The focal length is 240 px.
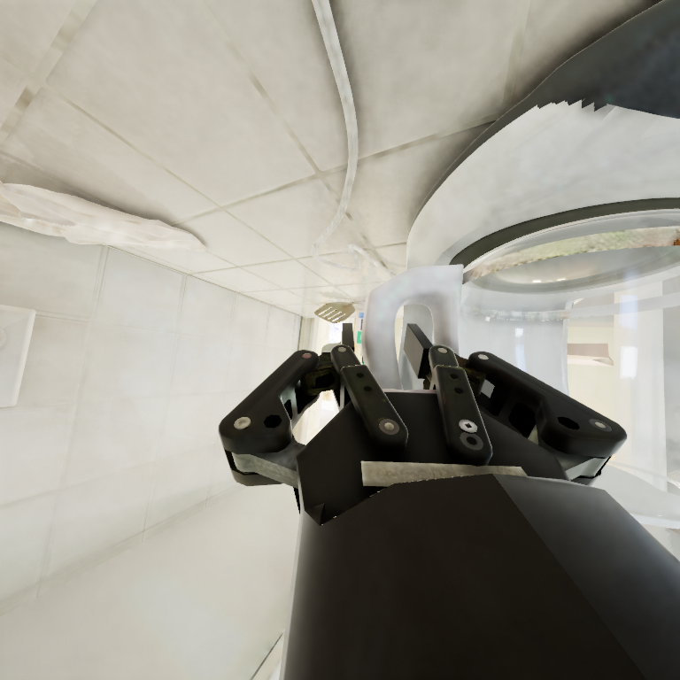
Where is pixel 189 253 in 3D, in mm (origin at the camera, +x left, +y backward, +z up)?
(217, -342, 125)

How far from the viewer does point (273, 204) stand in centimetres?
21.2

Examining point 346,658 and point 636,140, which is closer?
point 346,658

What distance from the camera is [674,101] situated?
8.1cm

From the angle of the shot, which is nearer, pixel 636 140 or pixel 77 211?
pixel 636 140

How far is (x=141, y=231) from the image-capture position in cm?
25.0

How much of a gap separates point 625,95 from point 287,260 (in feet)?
1.006

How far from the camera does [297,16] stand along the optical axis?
0.094 meters

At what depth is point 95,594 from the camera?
304 millimetres

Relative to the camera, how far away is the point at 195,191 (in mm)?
205

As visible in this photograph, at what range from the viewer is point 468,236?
5.68 inches

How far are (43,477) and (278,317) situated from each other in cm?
47.8

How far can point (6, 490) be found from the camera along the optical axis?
0.272m

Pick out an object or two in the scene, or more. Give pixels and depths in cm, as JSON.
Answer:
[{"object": "crumpled off-white sheet", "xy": [43, 213], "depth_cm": 20.9}, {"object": "white power cord", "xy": [351, 125], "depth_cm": 12.5}, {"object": "slotted turner", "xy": [350, 309], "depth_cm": 54.6}]

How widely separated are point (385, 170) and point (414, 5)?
76 millimetres

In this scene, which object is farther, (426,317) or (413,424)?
(426,317)

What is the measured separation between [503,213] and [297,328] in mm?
657

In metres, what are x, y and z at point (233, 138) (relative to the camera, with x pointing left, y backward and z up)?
(0.068, -0.151, 0.128)
